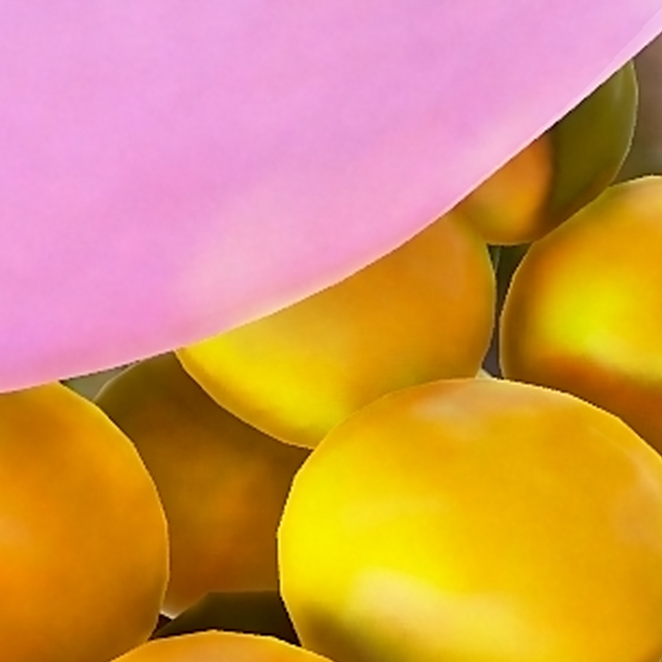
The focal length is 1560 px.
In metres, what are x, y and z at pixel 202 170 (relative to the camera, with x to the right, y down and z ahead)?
(-0.011, -0.014, 0.135)

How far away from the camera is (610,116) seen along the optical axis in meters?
0.271

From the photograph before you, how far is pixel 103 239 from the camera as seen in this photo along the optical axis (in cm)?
14.0

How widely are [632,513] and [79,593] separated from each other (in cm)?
8.2

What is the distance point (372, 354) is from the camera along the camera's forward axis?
0.837 feet

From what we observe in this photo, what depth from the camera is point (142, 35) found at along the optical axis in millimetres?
115

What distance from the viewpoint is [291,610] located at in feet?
0.781

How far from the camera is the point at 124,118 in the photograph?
12.3cm

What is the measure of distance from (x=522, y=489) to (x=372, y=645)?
0.102ft

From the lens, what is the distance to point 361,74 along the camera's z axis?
0.132 metres

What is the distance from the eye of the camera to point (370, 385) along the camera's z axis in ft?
0.846

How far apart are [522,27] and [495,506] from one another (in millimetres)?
95

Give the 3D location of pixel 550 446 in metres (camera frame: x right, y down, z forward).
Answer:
(0.032, 0.017, 0.228)

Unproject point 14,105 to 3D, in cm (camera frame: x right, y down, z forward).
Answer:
(-2.4, -1.7, 11.7)

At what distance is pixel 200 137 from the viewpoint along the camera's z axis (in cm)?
13.0
